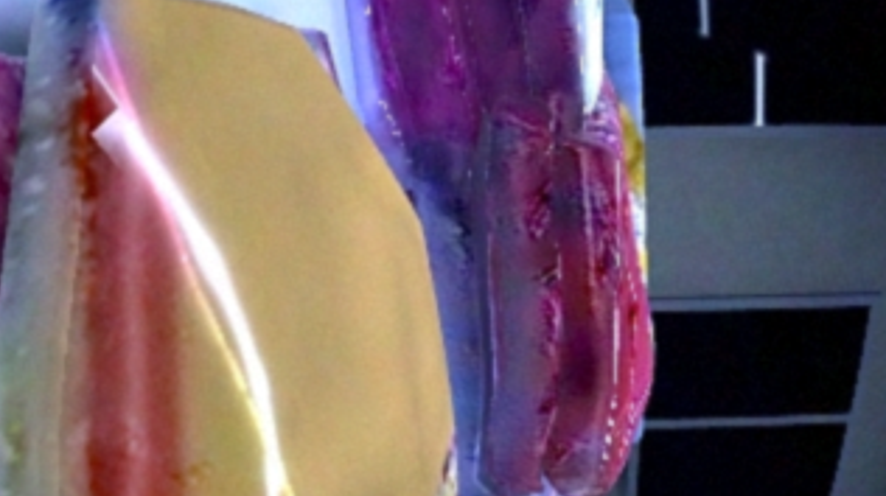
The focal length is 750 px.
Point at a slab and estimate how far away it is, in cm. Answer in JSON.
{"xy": [564, 60], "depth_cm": 53.6}
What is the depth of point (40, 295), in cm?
17.1
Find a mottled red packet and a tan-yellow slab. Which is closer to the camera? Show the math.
Mottled red packet: pixel (514, 222), depth ≈ 56.3 cm
Tan-yellow slab: pixel (200, 189), depth ≈ 21.0 cm
Depths: 21.0 < 56.3
Closer to the camera: tan-yellow slab
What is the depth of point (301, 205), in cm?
26.5
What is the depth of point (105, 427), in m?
0.18
